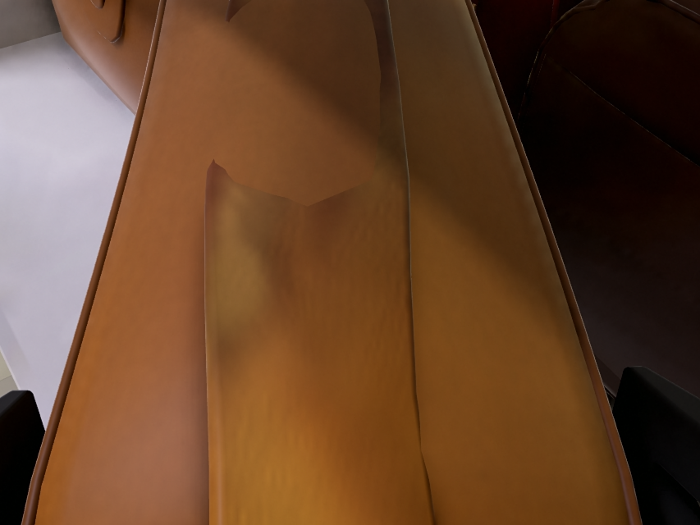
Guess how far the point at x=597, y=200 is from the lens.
9.7 inches
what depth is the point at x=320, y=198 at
4.1 inches
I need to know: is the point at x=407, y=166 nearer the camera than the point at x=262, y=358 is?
nope
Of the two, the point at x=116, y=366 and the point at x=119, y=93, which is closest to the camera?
the point at x=116, y=366
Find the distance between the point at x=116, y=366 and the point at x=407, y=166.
2.0 inches
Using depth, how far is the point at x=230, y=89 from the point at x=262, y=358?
2.4 inches
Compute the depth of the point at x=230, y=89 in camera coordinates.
4.9 inches
